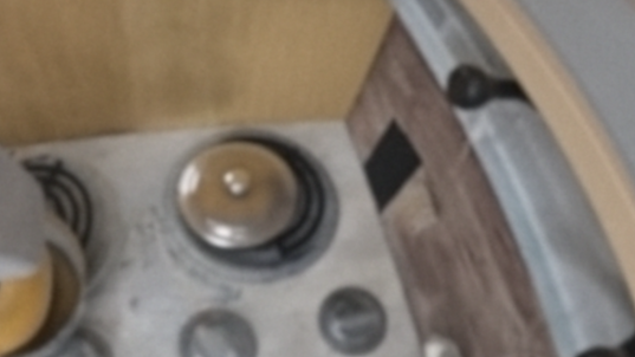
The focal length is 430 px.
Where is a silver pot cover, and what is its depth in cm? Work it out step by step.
Pixel: (256, 190)
Opposite edges: (178, 195), (296, 195)
Size in the image = 296 - 178 = 118 px
Actual size: about 8.2 cm
Depth = focal length * actual size / size in the image = 430 * 8.2 / 118 = 29.9 cm
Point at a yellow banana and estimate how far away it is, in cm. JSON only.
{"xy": [1, 325], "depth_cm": 17.5}
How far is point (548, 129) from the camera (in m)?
0.141
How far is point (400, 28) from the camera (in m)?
0.269
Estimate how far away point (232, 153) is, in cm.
30.4
